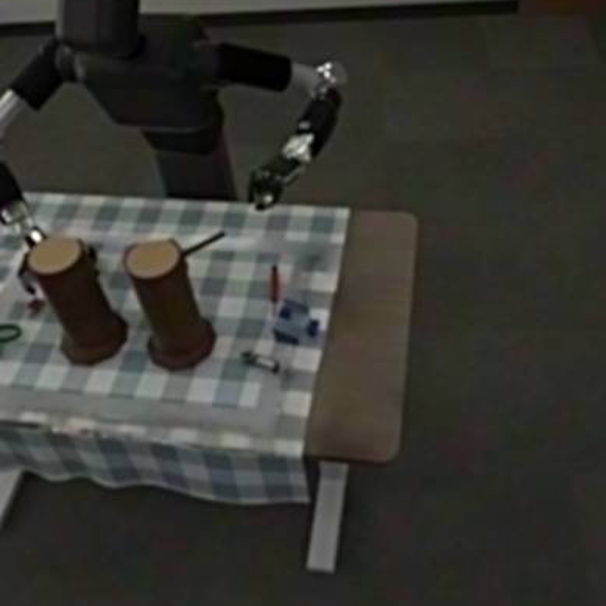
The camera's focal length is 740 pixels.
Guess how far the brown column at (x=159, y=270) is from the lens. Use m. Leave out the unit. 1.35
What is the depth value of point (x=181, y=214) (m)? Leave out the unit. 1.83
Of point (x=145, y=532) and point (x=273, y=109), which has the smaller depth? point (x=145, y=532)
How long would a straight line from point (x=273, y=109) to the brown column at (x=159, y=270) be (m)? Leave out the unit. 2.12
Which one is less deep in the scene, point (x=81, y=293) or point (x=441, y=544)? point (x=81, y=293)
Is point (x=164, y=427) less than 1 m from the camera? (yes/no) no
